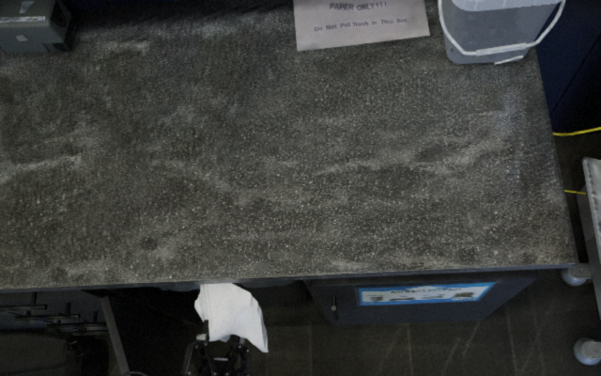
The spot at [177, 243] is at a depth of 1056 mm.
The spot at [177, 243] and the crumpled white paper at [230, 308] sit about 157 mm from each other.
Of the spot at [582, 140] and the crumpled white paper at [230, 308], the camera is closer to the crumpled white paper at [230, 308].
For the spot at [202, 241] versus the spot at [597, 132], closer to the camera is the spot at [202, 241].
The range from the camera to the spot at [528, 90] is 1080 mm.
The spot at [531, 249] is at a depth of 976 mm.
